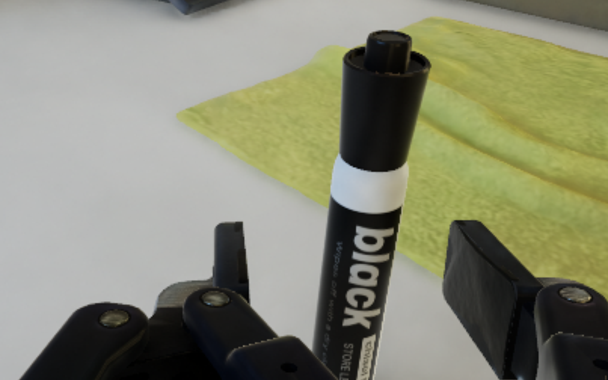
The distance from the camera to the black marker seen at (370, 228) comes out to 6.1 inches.
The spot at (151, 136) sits 14.1 inches from the camera.
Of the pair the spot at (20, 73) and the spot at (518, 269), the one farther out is the spot at (20, 73).
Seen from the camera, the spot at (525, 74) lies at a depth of 18.2 inches.
